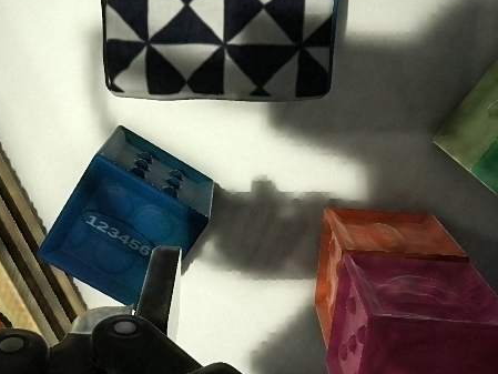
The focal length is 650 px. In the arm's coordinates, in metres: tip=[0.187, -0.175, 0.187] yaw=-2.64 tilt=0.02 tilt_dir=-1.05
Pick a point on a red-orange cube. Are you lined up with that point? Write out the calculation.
Red-orange cube: at (390, 225)
Where the gripper would land: (292, 137)
Gap right in the picture: about 0.049 m
Gap up in the picture: about -0.037 m
Picture right, in the arm's axes = (cos(yaw), sin(yaw)) = (cos(-2.64), sin(-2.64)) = (-0.877, -0.481)
Picture up, in the arm's axes = (-sin(yaw), cos(yaw)) = (0.481, -0.877)
Move = gap right * picture right + gap up * picture up = 0.049 * (-0.877, -0.481) + (-0.037) * (0.481, -0.877) = (-0.061, 0.009) m
Target = tip + move = (0.187, -0.175) + (-0.061, 0.009) = (0.126, -0.166) m
Length of the move = sqrt((-0.061)^2 + 0.009^2) = 0.062 m
Lined up (within 0.02 m)? 0.062 >= 0.02, so no
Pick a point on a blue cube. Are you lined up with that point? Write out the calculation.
Blue cube: at (123, 213)
Where the gripper would land: (292, 137)
Gap right in the picture: about -0.073 m
Gap up in the picture: about -0.024 m
Picture right, in the arm's axes = (cos(yaw), sin(yaw)) = (cos(-2.64), sin(-2.64)) = (-0.877, -0.481)
Picture up, in the arm's axes = (-sin(yaw), cos(yaw)) = (0.481, -0.877)
Move = gap right * picture right + gap up * picture up = -0.073 * (-0.877, -0.481) + (-0.024) * (0.481, -0.877) = (0.052, 0.056) m
Target = tip + move = (0.187, -0.175) + (0.052, 0.056) = (0.239, -0.119) m
Length of the move = sqrt(0.052^2 + 0.056^2) = 0.076 m
Lined up (within 0.02 m)? 0.076 >= 0.02, so no
